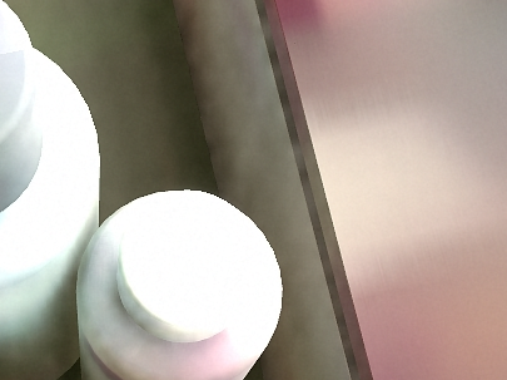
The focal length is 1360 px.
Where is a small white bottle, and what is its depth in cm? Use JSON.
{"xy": [175, 280], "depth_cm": 29.8}
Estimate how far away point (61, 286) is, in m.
0.337
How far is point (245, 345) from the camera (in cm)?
32.2
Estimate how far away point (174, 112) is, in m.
0.484
